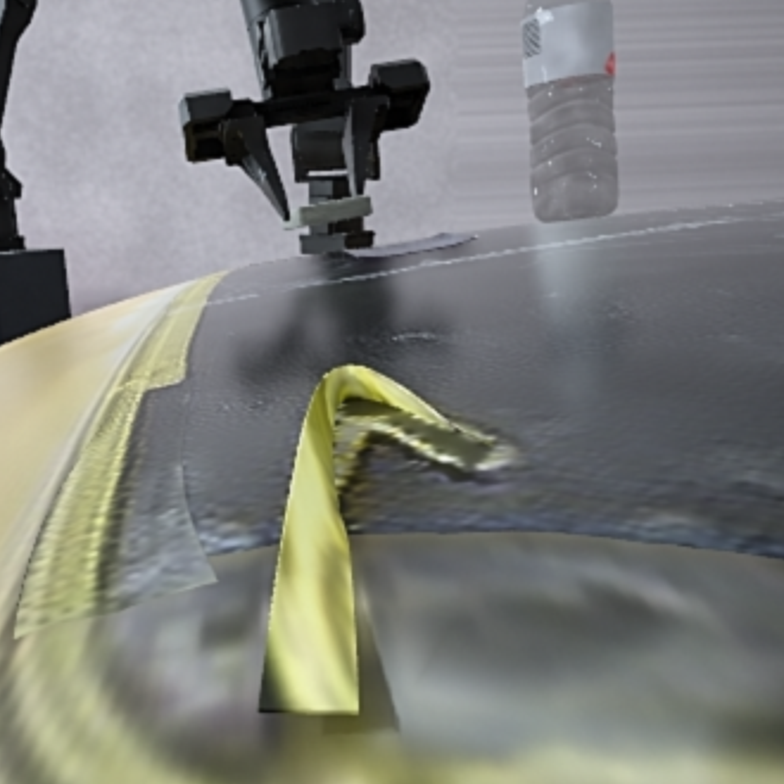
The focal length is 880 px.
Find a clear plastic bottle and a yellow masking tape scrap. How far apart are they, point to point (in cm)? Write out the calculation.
Clear plastic bottle: at (561, 46), depth ≈ 62.6 cm
Yellow masking tape scrap: at (324, 633), depth ≈ 12.0 cm
Difference in the image plane ≈ 35.4 cm
Depth difference = 62.6 − 12.0 = 50.6 cm
Distance = √(difference in the image plane² + depth difference²) = √(35.4² + 50.6²) = 61.8 cm
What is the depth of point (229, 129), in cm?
63.3
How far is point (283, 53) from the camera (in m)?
0.594
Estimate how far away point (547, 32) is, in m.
0.629
